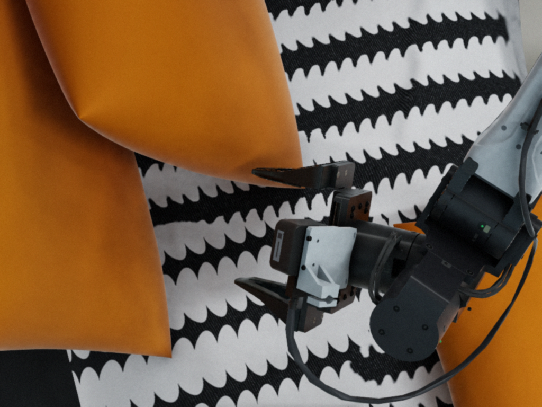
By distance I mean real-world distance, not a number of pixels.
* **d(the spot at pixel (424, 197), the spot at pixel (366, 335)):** 0.15 m
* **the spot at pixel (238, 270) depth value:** 1.27 m
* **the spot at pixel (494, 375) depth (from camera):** 1.14 m
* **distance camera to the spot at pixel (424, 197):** 1.29 m
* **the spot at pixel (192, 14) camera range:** 1.05 m
